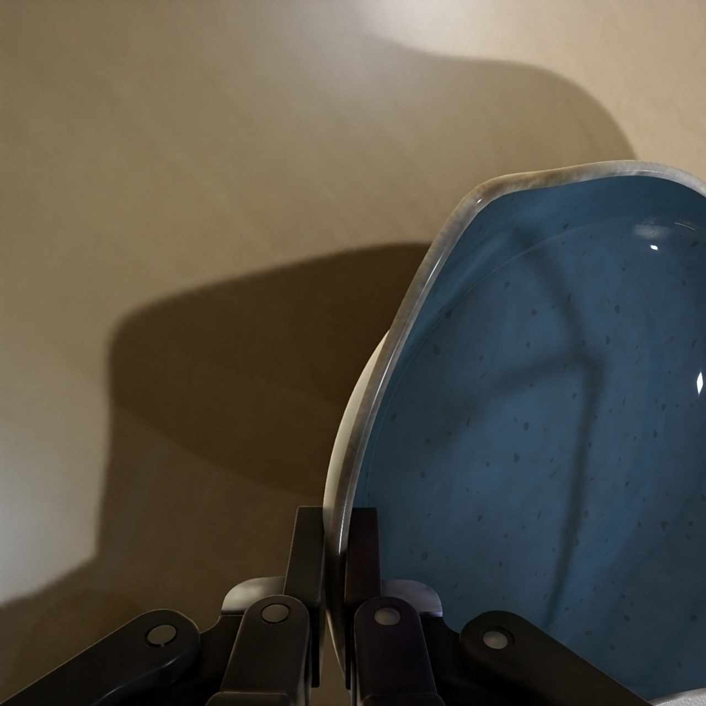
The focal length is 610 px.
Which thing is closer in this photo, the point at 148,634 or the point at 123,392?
the point at 148,634

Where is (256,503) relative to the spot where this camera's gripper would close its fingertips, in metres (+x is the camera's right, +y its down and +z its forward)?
(-0.027, 0.001, 0.042)

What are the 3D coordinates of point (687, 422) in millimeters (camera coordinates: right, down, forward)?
(127, 26, 234)

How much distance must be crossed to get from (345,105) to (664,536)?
0.20 m

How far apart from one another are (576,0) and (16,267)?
0.675 feet

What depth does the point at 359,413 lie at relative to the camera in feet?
0.42

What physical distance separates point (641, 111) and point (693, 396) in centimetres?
11.6

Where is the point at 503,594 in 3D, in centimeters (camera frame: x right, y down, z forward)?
(5.0, 8.0, 20.4)

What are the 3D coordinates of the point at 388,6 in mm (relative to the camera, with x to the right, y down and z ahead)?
(11, -104, 185)

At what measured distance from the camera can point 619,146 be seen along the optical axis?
9.71 inches

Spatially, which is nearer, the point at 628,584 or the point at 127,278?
the point at 127,278

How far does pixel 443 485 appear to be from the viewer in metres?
0.18

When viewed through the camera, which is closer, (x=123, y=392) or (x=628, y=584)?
(x=123, y=392)

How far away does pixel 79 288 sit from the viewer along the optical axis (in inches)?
6.25

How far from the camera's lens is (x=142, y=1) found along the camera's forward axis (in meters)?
0.15

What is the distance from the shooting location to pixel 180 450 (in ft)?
0.59

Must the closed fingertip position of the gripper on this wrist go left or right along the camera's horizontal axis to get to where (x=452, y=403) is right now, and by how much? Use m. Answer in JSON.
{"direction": "right", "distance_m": 0.032}

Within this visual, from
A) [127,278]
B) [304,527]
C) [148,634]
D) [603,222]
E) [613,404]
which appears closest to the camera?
[148,634]

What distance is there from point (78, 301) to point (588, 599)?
202 mm

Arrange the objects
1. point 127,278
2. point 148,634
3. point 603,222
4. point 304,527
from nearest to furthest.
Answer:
1. point 148,634
2. point 304,527
3. point 127,278
4. point 603,222

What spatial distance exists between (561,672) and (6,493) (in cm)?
13.9

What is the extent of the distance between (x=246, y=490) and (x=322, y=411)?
1.37 inches

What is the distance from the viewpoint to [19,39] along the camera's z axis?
5.58 inches

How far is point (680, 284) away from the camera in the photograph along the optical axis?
0.694 ft

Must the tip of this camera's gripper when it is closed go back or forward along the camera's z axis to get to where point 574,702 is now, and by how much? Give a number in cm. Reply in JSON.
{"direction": "back", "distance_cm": 6.6}

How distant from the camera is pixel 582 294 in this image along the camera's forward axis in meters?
0.20

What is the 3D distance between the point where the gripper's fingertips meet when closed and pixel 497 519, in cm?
6.4
